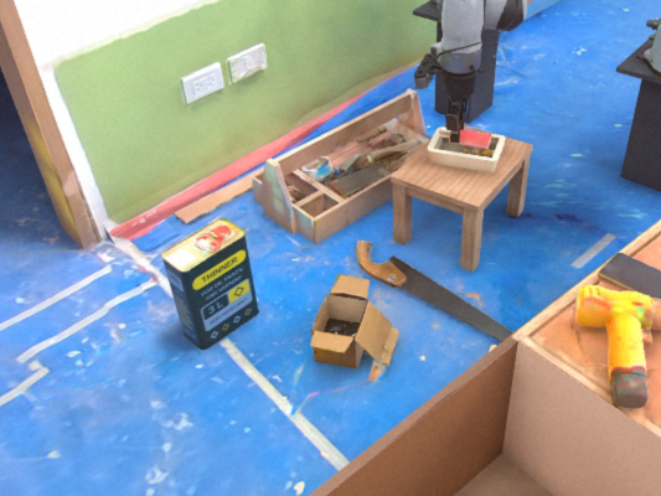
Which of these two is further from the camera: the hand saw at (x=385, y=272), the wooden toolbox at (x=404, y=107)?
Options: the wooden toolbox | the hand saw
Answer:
the wooden toolbox
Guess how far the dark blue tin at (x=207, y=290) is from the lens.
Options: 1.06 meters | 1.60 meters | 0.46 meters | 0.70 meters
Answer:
1.60 meters
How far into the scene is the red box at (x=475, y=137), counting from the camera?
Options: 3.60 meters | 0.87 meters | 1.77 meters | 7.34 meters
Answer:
1.77 meters
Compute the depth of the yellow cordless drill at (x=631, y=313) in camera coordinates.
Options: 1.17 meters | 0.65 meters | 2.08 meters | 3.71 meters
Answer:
1.17 meters
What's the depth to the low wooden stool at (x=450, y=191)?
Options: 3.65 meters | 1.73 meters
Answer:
1.73 meters
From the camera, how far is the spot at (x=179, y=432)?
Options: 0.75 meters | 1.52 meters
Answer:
1.52 meters
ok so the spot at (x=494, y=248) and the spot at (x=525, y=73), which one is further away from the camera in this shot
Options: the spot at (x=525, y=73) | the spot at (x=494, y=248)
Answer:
the spot at (x=525, y=73)
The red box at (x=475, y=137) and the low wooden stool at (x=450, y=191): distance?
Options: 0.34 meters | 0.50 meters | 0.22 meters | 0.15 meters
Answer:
0.15 meters
